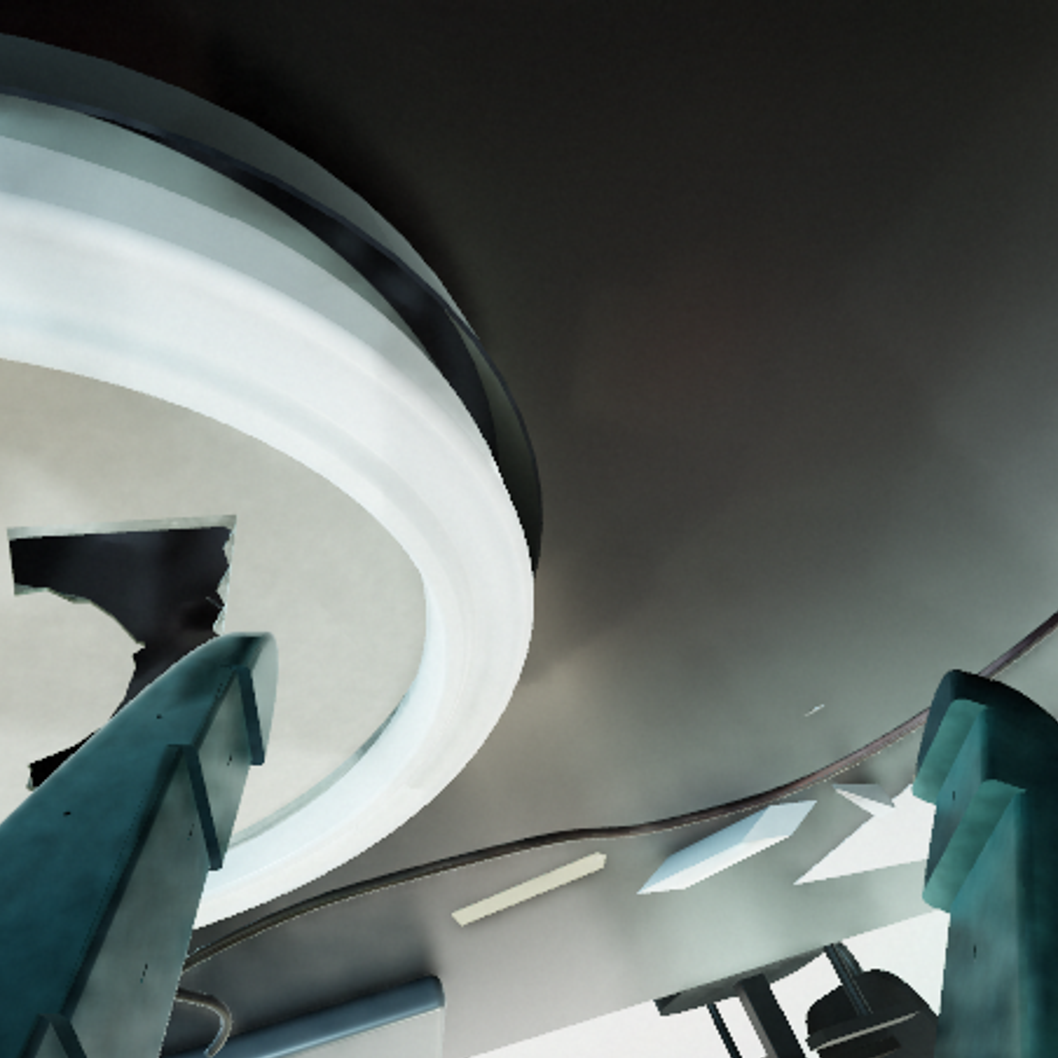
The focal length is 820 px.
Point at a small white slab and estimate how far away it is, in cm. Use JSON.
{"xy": [670, 874], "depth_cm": 34.3}
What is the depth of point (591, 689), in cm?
23.0
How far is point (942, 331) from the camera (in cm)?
16.3
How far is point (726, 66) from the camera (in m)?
0.113
